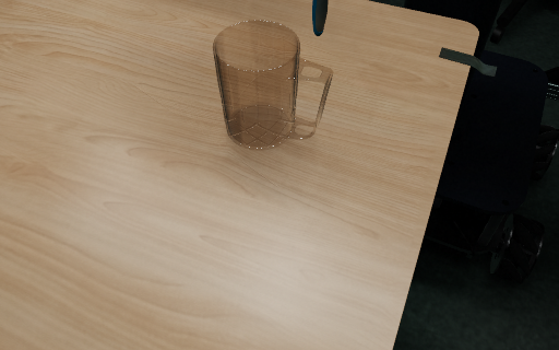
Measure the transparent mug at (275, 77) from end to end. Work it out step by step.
Real size: about 11.4 cm
Opposite edges: (265, 20), (286, 140)
Size in the image = sqrt((286 - 265)^2 + (140 - 20)^2) = 122 px
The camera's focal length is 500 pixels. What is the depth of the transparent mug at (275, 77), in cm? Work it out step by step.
Depth = focal length * real size / size in the image = 500 * 11.4 / 122 = 46.7 cm
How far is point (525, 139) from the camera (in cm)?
101.2
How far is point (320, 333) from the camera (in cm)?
36.9
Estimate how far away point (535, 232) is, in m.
1.013
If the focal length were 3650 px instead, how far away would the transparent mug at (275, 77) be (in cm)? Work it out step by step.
Depth = focal length * real size / size in the image = 3650 * 11.4 / 122 = 341.1 cm
